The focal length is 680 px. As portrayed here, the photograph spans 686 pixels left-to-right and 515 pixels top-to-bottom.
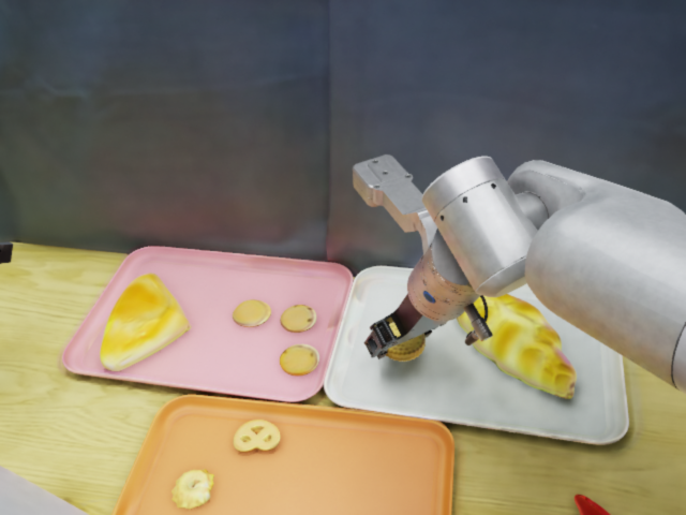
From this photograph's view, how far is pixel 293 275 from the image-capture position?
2.822ft

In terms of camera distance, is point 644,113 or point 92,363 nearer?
point 644,113

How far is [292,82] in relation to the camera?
71.6 cm

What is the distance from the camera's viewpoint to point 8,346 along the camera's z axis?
0.804 m

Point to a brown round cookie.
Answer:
[252, 312]

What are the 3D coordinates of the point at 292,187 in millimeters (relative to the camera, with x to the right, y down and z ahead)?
(-61, -84, 807)

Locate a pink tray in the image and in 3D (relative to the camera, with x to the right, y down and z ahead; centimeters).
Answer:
(223, 287), at (-15.0, 3.7, 85.2)

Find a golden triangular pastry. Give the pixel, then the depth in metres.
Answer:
[138,313], 0.768 metres

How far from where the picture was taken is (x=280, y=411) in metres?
0.694

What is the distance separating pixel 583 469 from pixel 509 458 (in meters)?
0.068

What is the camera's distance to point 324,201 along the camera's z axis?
812 mm

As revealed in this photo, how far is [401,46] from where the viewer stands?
2.053 ft

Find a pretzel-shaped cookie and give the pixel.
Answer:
(259,433)

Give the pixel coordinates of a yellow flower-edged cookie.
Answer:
(189, 489)

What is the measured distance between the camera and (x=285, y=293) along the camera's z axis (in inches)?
32.91

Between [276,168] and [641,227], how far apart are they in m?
0.496

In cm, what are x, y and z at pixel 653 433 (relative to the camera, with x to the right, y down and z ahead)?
(30.2, 17.2, 65.9)

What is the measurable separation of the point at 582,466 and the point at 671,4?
0.416 m

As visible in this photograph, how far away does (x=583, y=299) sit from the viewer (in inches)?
14.68

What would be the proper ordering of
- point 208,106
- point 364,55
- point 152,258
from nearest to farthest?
point 364,55 → point 208,106 → point 152,258

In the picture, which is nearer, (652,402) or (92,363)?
(652,402)

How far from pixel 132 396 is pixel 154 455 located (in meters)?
0.089
